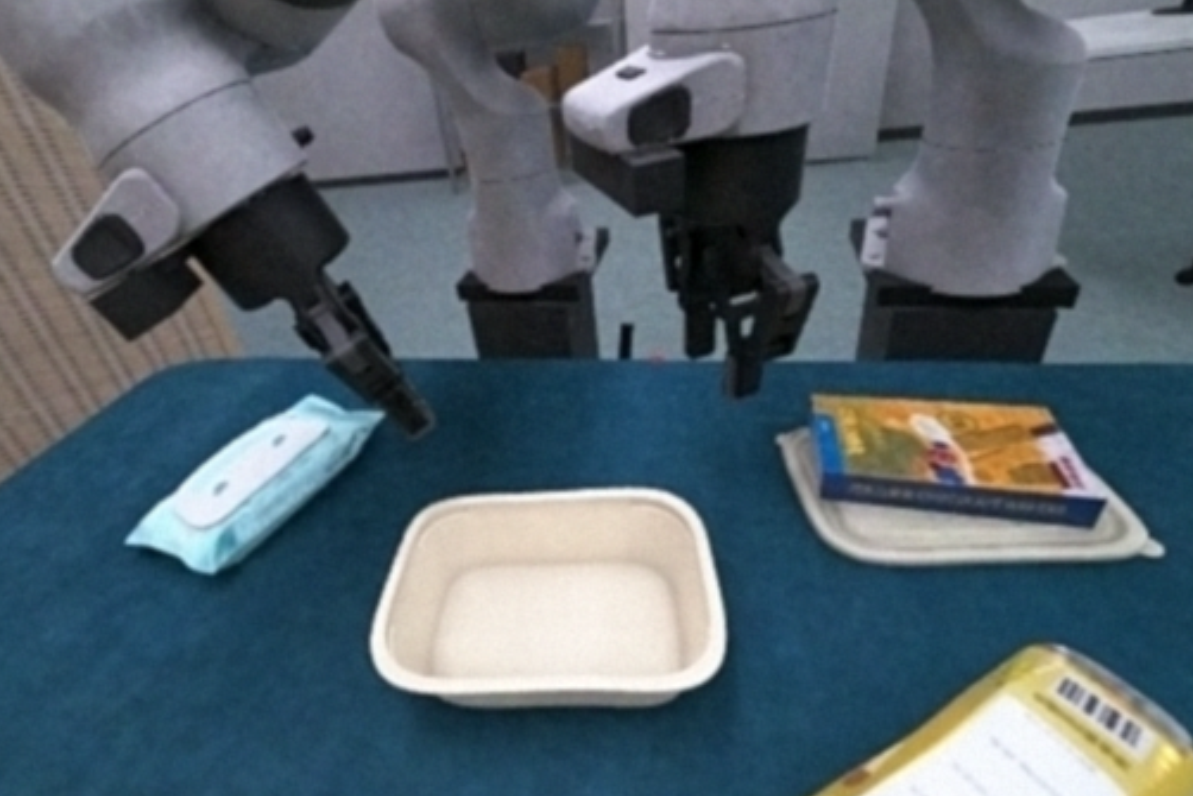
Operator: Is the cream food container seen at (649, 604) more than 10 inches in width?
A: Yes B: No
Robot: B: No
Operator: i need the depth for the cream food container seen at (649, 604)
A: 4.0 inches B: 26.6 inches C: 14.1 inches D: 7.5 inches
Robot: C: 14.1 inches
Operator: Sanity check: how long is the cream food container seen at (649, 604) really?
A: 10.8 inches B: 7.4 inches
Robot: B: 7.4 inches
Operator: nearer the camera? the yellow drink bottle seen at (1018, 759) or the yellow snack box seen at (1025, 464)
A: the yellow drink bottle B: the yellow snack box
Robot: A: the yellow drink bottle
Operator: The light blue wet wipes pack seen at (319, 438) is how far from the camera?
A: 9.2 inches B: 19.8 inches C: 4.3 inches
Robot: B: 19.8 inches
